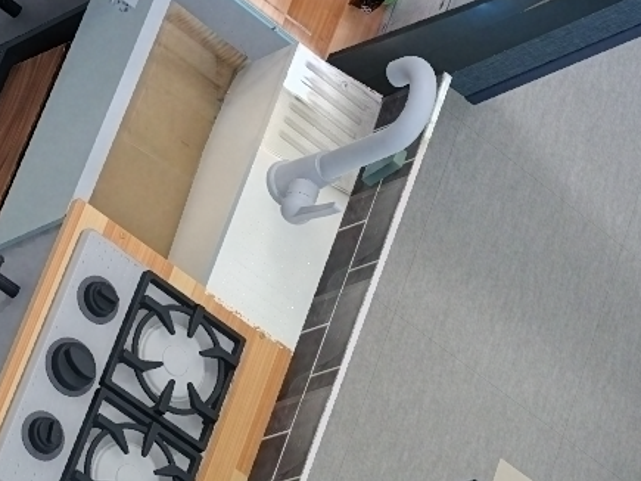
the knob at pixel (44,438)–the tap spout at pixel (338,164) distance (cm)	44
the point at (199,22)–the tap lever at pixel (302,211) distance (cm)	28
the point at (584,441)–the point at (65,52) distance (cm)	106
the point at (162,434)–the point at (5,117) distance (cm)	53
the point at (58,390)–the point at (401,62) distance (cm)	48
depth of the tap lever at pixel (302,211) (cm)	357
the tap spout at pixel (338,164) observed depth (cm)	357
